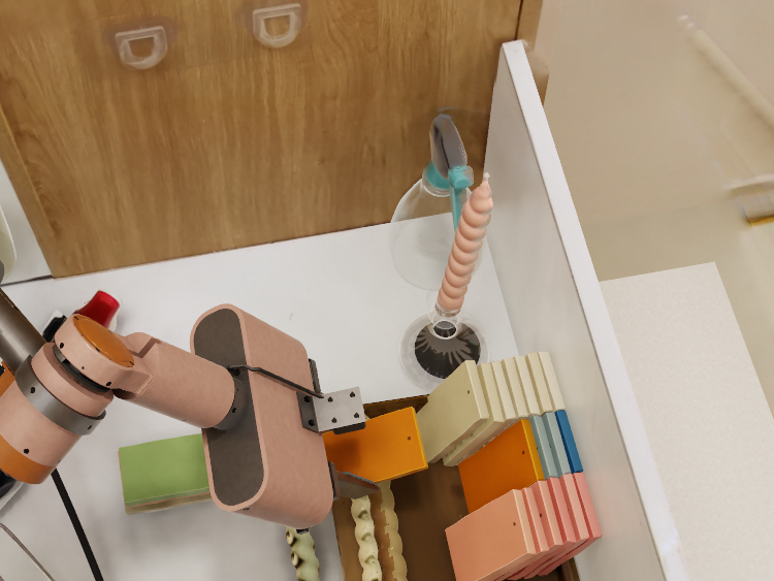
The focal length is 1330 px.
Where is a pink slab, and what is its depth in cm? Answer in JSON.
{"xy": [496, 526], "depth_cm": 100.8}
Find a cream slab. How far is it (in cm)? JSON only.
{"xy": [517, 402], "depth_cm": 102.5}
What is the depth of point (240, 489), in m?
0.873
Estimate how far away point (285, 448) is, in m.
0.895
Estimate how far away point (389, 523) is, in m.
1.058
